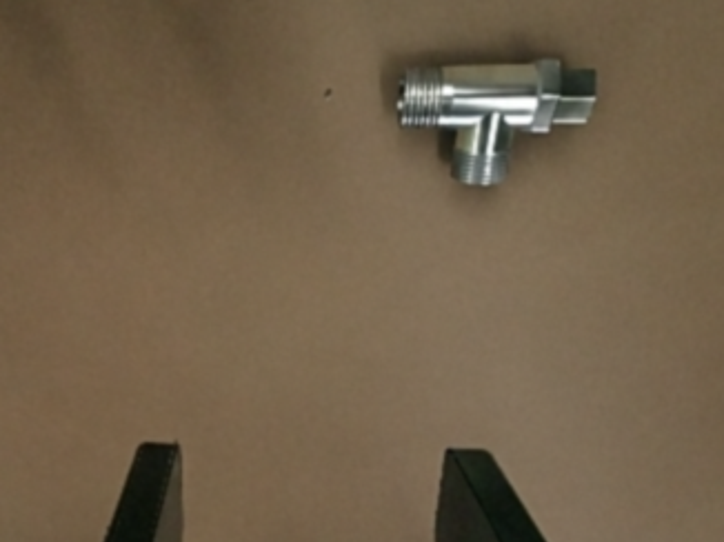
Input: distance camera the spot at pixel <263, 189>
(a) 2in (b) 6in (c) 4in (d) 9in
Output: d
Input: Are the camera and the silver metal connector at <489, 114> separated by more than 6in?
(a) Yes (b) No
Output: a
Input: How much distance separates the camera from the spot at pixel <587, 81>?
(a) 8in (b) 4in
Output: a
